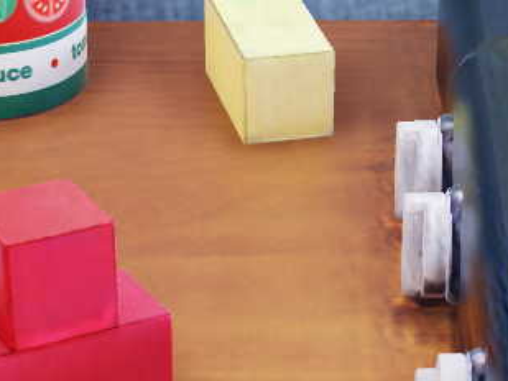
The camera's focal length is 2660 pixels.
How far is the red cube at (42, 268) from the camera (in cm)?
69.0
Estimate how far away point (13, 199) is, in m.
0.661
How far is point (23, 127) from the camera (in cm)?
84.6
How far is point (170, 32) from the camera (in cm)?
91.2
